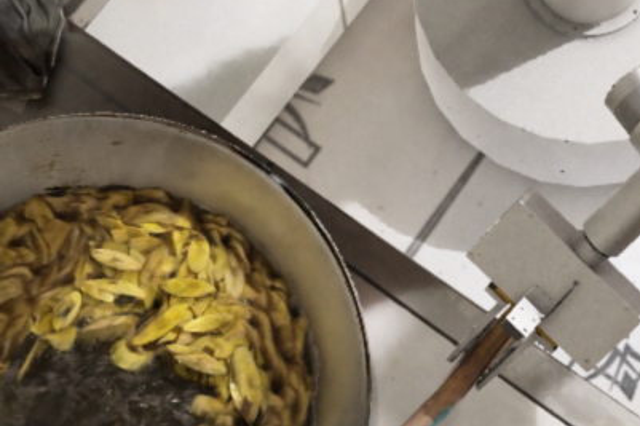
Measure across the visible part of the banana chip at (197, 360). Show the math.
Physical size ≈ 6.9 cm
Edge pixels: (166, 348), (226, 372)
Size in the image = √((226 − 166)² + (372 − 348)²) = 65 px
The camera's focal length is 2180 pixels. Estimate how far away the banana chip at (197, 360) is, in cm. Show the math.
Depth = focal length × physical size ÷ size in the image = 2180 × 6.9 ÷ 65 = 231.4 cm
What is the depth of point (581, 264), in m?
2.06
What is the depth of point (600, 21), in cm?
311.0
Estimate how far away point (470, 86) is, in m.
3.10
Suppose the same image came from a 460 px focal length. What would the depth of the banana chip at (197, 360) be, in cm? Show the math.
Depth = focal length × physical size ÷ size in the image = 460 × 6.9 ÷ 65 = 48.8 cm
